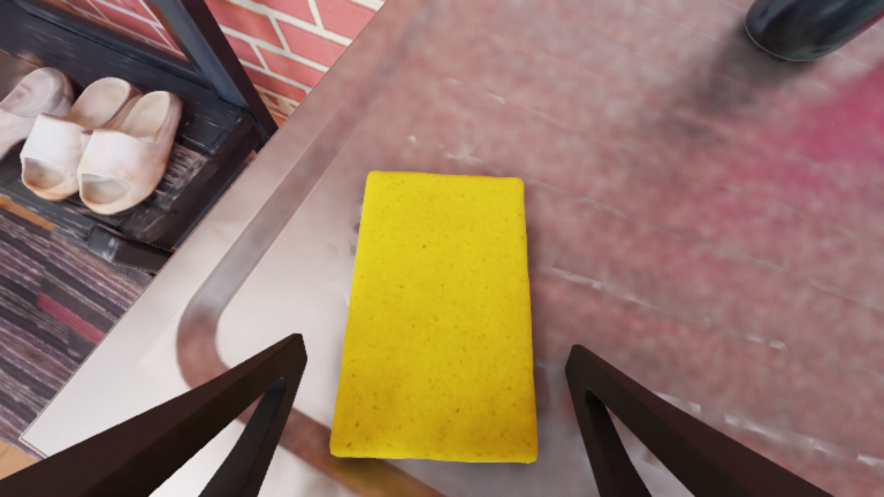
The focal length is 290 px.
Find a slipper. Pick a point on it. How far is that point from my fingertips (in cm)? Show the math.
Where the fingertips would meet: pixel (437, 352), depth ~ 10.8 cm
Slipper: pixel (151, 137), depth ~ 56.3 cm
Forward = object depth - fingertip depth = 56.3 - 10.8 = 45.5 cm
Right of the fingertips ~ -57.0 cm
Down from the fingertips ~ -25.7 cm
Total distance = sqrt(forward**2 + right**2 + down**2) = sqrt(45.5**2 + (-57.0)**2 + (-25.7)**2) = 77.3 cm
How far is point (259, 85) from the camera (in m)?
0.872
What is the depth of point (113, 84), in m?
0.594
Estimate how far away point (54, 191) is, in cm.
51.8
